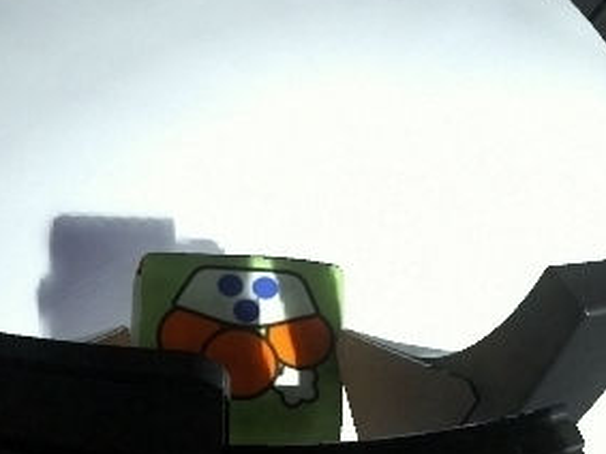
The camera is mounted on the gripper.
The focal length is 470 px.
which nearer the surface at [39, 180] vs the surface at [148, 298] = surface at [148, 298]
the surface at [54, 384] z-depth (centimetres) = 3.8
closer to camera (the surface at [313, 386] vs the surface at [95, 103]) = surface at [313, 386]
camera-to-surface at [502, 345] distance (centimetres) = 7.1
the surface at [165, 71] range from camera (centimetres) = 46.2
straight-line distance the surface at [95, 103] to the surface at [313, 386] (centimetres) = 39.5
